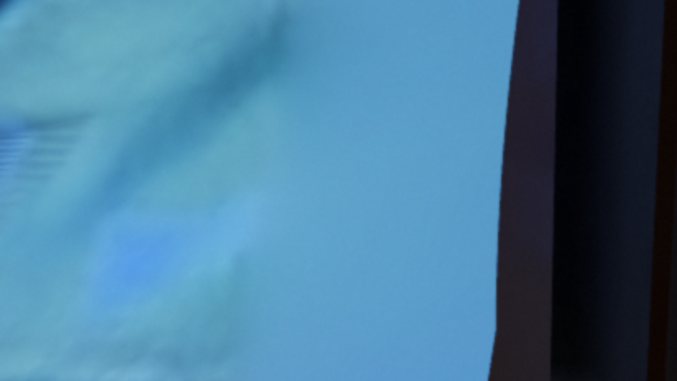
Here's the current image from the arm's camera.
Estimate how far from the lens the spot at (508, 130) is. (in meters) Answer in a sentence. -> The camera is separated from the spot at (508, 130) by 1.157 meters.
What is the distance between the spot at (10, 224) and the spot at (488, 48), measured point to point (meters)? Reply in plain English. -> Straight-line distance, the spot at (10, 224) to the spot at (488, 48): 0.193 meters.
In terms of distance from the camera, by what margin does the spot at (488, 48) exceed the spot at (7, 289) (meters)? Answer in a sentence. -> The range offset of the spot at (488, 48) beyond the spot at (7, 289) is 0.175 meters.
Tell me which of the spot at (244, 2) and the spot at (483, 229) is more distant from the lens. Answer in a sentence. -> Between the spot at (244, 2) and the spot at (483, 229), the greater distance from the camera belongs to the spot at (483, 229).
